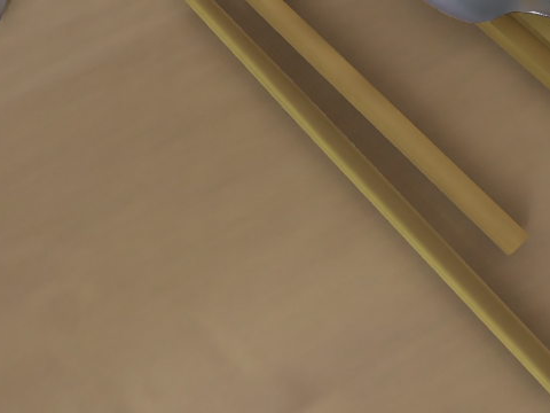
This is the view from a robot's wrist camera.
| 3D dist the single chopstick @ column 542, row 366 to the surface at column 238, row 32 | 5 inches. |
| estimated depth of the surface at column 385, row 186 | 8 inches. |
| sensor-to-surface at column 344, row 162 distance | 8 inches. |
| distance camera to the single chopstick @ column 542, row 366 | 7 inches. |
